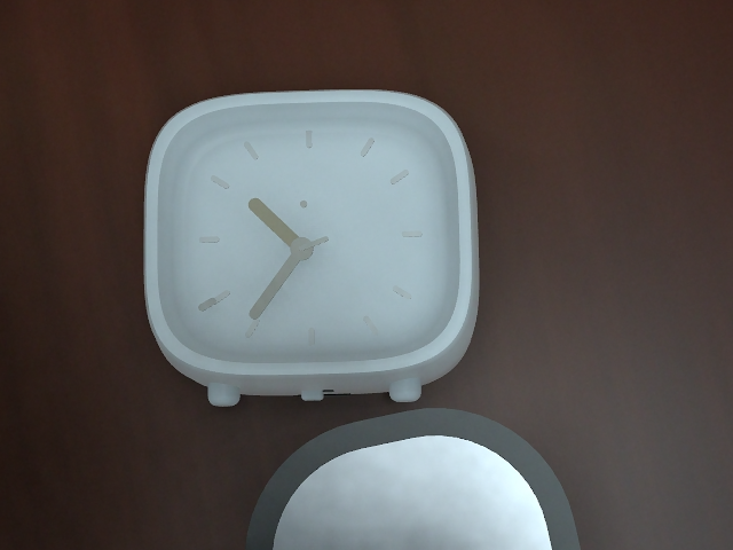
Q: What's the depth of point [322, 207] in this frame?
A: 42 cm
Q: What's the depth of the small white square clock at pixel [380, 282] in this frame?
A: 42 cm
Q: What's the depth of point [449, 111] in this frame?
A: 46 cm
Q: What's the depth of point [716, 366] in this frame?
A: 44 cm
